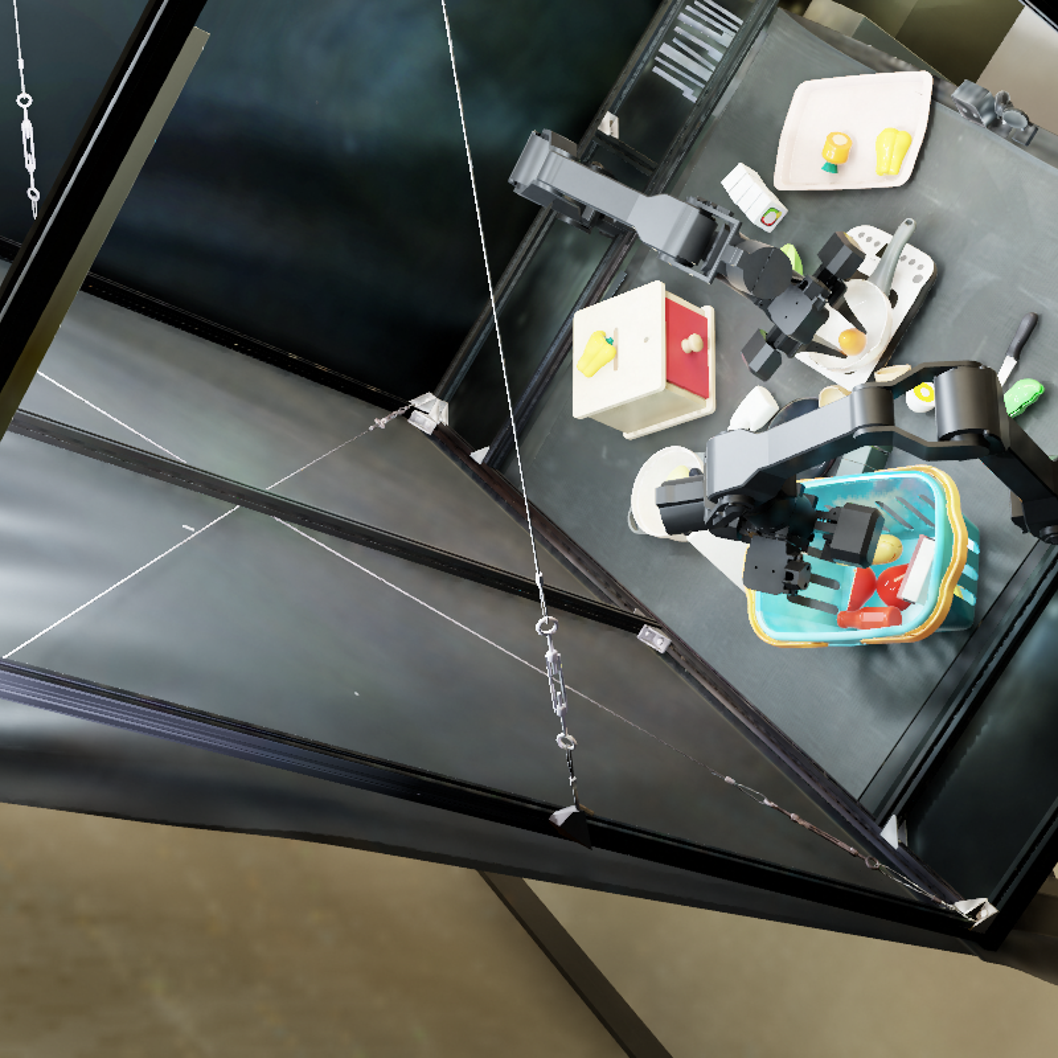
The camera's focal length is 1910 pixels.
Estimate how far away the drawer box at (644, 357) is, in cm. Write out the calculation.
True span ≈ 20.2 cm
Edge pixels: (644, 285), (644, 435)
Span in pixels = 435 − 285 = 150 px
Distance = focal length × true span ÷ span in pixels = 1910 × 20.2 ÷ 150 = 257.2 cm
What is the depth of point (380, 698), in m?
1.672
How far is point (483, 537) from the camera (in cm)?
240.6
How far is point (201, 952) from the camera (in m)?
2.680
